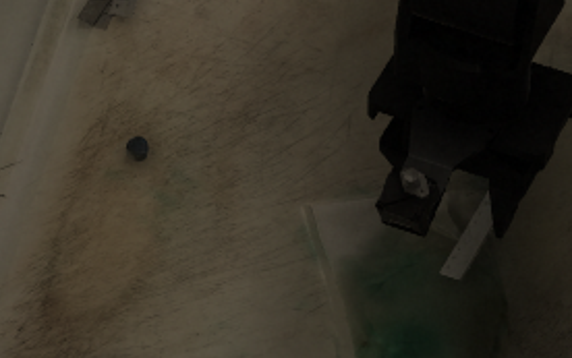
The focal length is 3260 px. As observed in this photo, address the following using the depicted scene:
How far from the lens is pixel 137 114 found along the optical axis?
1.906 m

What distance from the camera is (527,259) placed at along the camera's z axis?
71.90 inches

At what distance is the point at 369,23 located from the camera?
1.959 meters

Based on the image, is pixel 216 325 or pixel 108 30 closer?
pixel 216 325

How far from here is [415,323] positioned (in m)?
1.792

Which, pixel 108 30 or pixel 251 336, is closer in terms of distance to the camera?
pixel 251 336

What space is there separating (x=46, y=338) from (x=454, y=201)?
0.248m

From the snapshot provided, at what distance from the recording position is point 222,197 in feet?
6.101

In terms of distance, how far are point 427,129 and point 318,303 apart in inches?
5.76

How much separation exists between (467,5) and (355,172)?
242 mm

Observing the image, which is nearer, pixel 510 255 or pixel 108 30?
pixel 510 255

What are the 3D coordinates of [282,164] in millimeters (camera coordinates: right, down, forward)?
(-2, -8, 1878)

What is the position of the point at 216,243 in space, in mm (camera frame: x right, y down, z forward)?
(-39, 36, 1835)

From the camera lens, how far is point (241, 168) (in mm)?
1875

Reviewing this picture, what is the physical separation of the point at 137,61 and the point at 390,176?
309mm

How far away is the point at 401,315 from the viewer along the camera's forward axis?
5.892ft

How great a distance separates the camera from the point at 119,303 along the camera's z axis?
180.5 cm
